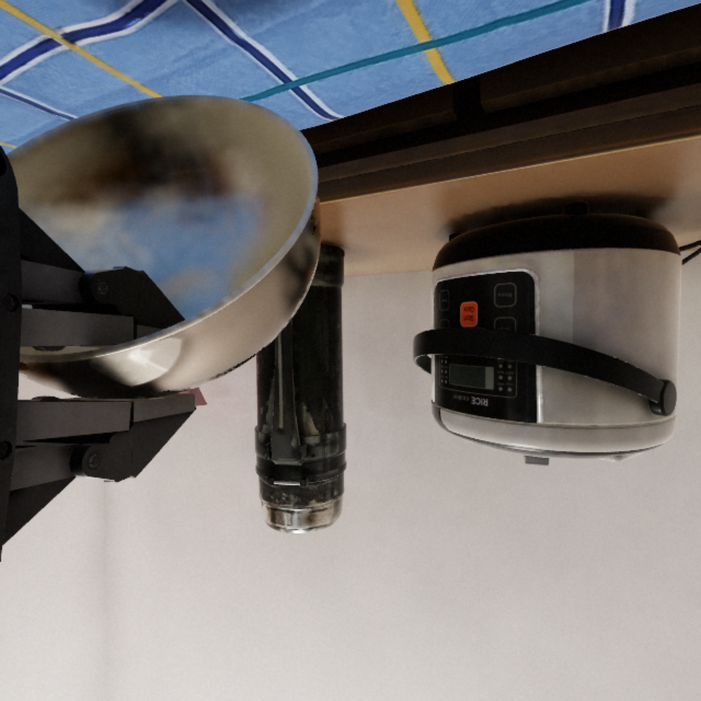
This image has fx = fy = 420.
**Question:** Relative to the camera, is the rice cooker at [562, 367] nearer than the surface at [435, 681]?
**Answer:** Yes.

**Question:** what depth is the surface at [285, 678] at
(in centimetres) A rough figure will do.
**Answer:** The camera sees the surface at [285, 678] at a depth of 91 cm.

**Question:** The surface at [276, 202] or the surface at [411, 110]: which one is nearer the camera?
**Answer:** The nearer to the camera, of the surface at [276, 202] and the surface at [411, 110], is the surface at [276, 202].

